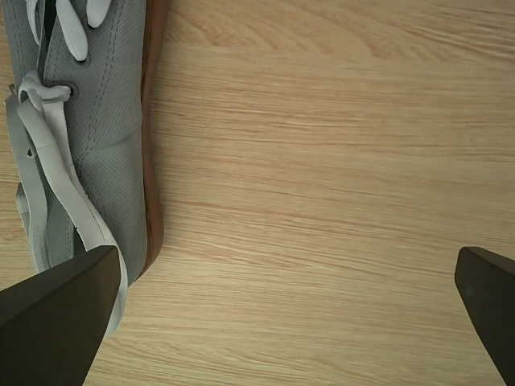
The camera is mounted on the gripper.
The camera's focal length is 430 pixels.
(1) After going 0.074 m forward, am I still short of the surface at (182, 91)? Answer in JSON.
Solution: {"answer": true}
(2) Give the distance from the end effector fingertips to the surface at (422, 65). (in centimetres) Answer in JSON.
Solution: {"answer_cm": 18.4}
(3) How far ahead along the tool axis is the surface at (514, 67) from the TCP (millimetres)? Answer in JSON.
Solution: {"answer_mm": 155}
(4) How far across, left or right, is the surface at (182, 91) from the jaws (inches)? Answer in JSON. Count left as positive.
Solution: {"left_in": 2.0}
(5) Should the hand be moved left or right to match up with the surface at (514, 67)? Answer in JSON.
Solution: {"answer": "right"}
